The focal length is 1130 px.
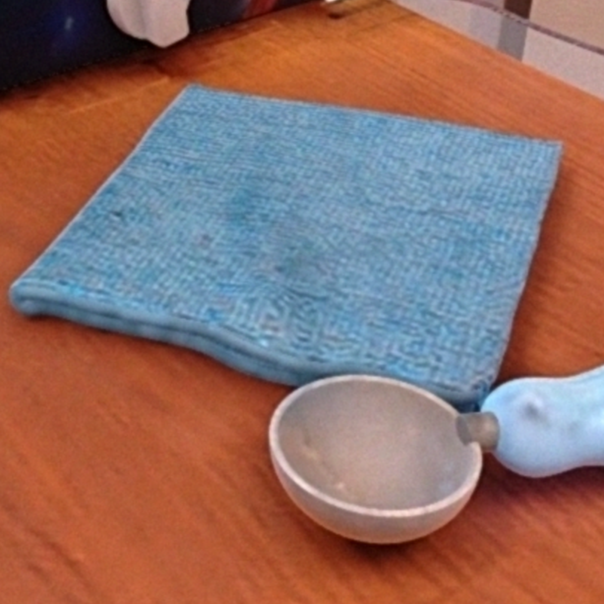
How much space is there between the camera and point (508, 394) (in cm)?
19.7

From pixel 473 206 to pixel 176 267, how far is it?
0.239 feet

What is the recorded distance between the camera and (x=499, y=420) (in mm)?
195

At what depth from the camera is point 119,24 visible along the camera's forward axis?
32.8cm

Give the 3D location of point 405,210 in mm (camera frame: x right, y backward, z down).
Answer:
(24, -266, -21)

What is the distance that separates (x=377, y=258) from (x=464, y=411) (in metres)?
0.047

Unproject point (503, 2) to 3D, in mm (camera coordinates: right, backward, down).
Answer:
(110, -637, -163)

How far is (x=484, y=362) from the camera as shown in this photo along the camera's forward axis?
222 millimetres

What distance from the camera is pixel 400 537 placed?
0.181 m

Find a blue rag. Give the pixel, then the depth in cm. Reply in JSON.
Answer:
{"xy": [304, 267], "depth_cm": 24.5}

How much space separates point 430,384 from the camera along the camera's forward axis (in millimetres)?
216

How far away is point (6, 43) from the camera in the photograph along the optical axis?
314 millimetres

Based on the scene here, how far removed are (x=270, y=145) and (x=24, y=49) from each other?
0.265 ft

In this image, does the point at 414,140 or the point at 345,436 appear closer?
the point at 345,436

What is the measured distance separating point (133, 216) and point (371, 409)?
8.4 cm

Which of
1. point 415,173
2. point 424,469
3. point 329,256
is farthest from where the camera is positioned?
point 415,173

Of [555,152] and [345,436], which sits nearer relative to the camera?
[345,436]

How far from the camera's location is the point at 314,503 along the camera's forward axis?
0.179 metres
